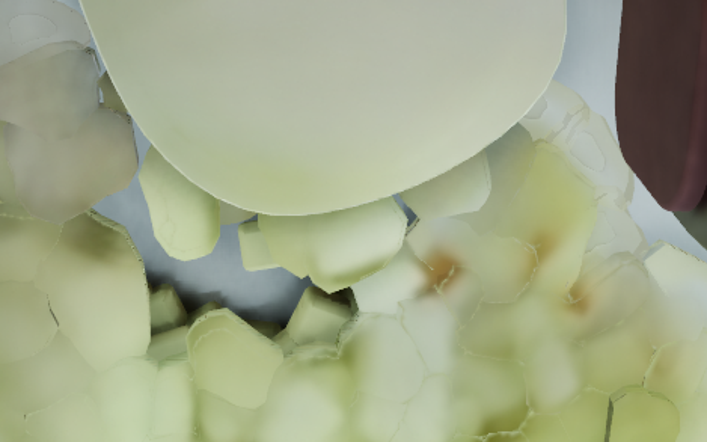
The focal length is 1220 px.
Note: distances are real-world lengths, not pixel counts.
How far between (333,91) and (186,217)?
32 millimetres

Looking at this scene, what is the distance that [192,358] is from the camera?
19.6cm

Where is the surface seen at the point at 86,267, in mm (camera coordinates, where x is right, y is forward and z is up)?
(-42, 191, -7)

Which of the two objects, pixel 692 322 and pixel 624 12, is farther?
pixel 692 322

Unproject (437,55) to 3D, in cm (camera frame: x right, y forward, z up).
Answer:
(1.2, 17.4, 2.4)

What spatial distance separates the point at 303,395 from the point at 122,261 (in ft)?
0.117

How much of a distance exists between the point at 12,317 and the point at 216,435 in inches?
1.45

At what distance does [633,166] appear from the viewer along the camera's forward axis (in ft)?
0.461

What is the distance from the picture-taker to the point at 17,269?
189 mm

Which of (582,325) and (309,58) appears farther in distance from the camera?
(582,325)

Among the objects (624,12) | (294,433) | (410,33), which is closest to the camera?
(624,12)

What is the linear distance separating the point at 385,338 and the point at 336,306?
1.1 centimetres

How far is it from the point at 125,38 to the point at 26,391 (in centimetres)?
5.9

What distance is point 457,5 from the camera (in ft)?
0.564

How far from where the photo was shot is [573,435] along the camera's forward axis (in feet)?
0.650

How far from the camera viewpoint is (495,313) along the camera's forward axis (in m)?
0.191

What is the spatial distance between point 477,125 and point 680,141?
5.8 centimetres

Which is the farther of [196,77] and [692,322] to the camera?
[692,322]

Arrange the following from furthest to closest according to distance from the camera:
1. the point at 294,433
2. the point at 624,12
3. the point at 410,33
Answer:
the point at 294,433, the point at 410,33, the point at 624,12

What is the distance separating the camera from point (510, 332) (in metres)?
0.193

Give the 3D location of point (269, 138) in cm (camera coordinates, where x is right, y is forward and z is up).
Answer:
(-1.2, 17.7, 1.2)

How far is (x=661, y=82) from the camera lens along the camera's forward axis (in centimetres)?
13.0

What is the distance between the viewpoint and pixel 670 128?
4.98 inches
